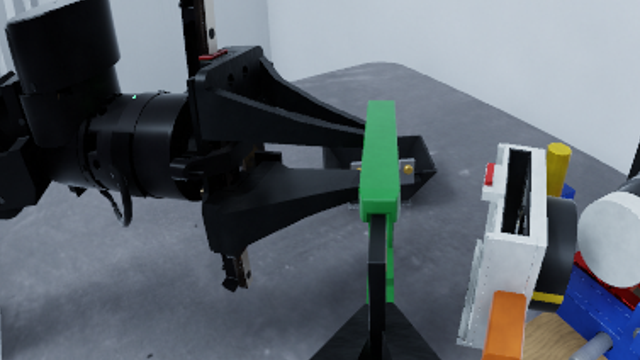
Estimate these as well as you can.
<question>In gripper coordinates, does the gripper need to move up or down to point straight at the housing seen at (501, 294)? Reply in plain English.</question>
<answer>Move down.</answer>
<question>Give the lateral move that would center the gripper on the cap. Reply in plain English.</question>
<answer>I'd say 0.134 meters to the right.</answer>
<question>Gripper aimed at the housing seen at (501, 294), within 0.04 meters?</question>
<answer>No</answer>
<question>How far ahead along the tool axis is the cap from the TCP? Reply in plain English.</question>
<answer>I'd say 0.099 meters.</answer>
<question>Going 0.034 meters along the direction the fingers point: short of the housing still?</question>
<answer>Yes</answer>
